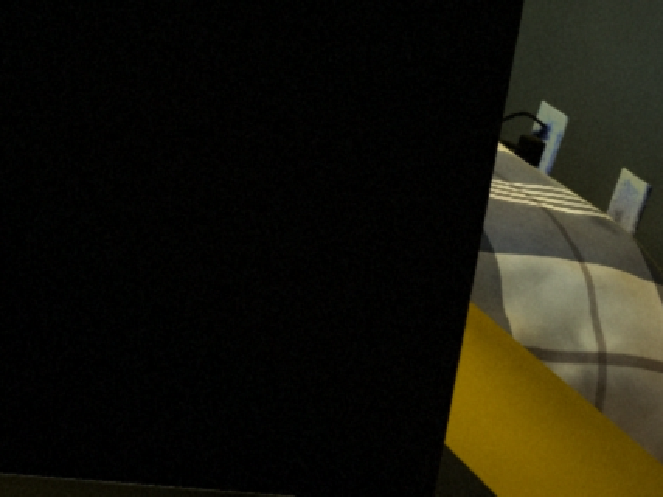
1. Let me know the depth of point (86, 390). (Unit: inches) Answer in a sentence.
Point (86, 390) has a depth from the camera of 23.5 in.
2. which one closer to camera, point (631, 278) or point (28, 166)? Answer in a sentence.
When point (631, 278) and point (28, 166) are compared by distance to the camera, the closer is point (28, 166).
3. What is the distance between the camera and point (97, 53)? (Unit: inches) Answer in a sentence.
From the lens, point (97, 53) is about 23.0 in away.
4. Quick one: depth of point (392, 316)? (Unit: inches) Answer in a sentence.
From where the picture was taken, point (392, 316) is about 25.0 in away.
